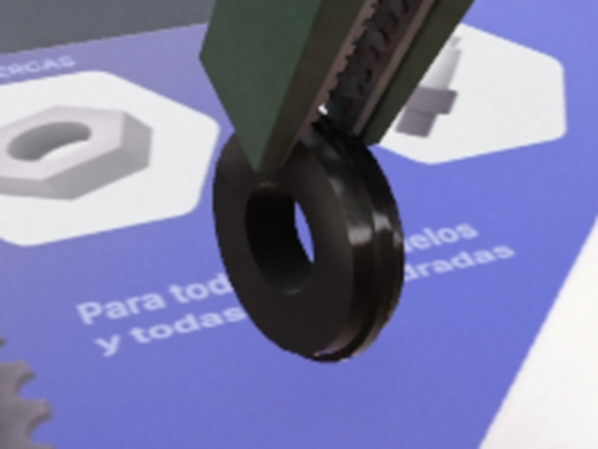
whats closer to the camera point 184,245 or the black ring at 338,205 Going with the black ring at 338,205.
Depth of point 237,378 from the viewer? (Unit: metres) Depth: 0.328 metres.
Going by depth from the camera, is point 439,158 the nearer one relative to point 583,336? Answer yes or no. no
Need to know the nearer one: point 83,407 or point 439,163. Should be point 83,407.
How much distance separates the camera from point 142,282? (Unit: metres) It's roughly 0.353 metres from the lens.
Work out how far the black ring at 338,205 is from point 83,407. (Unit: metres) 0.102 metres or so.
